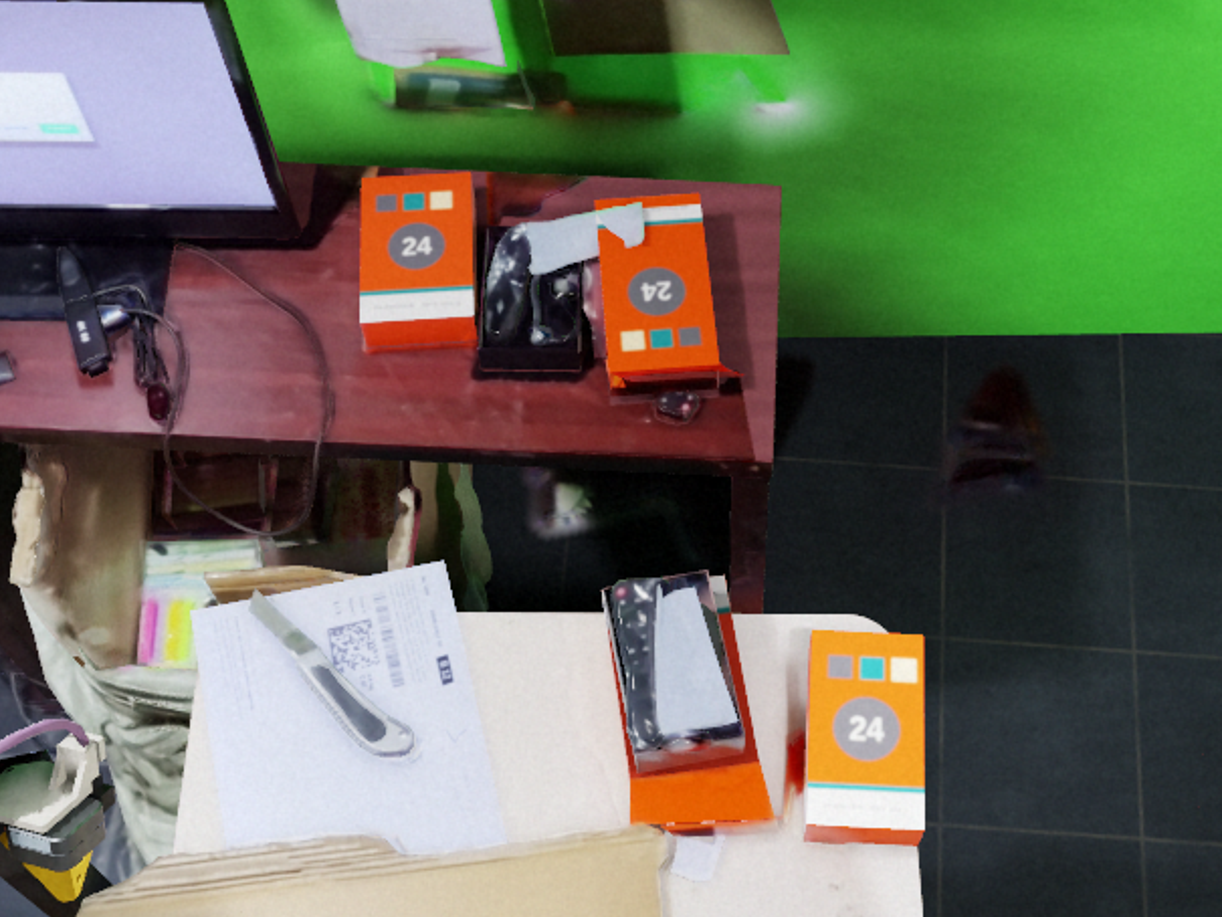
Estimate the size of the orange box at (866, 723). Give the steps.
Physical size ≈ 17.2 cm
Endpoints: (863, 843), (869, 632)
Apparent size = √((869 − 863)² + (843 − 632)²) = 211 px
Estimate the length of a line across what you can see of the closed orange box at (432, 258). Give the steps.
Physical size ≈ 10.9 cm
Endpoints: (359, 260), (476, 258)
Apparent size = √((476 − 359)² + (260 − 258)²) = 117 px
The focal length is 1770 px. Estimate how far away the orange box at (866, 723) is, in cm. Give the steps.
Depth = focal length × physical size / apparent size = 1770 × 17.2 / 211 = 144.3 cm
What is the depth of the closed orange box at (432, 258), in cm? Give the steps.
Depth = focal length × physical size / apparent size = 1770 × 10.9 / 117 = 164.9 cm
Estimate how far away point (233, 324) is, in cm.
167.2
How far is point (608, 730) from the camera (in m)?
1.455
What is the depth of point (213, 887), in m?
1.372
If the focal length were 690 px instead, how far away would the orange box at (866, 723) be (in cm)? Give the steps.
Depth = focal length × physical size / apparent size = 690 × 17.2 / 211 = 56.2 cm
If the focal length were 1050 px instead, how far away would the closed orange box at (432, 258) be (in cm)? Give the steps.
Depth = focal length × physical size / apparent size = 1050 × 10.9 / 117 = 97.8 cm
